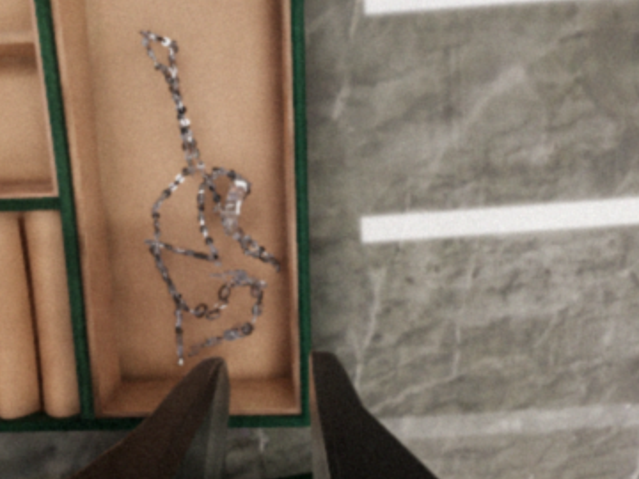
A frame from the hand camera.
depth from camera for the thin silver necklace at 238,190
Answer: Estimated at 148 millimeters.
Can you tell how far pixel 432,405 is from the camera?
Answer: It's about 181 millimeters away.
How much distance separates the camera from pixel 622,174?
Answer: About 168 millimeters from the camera.
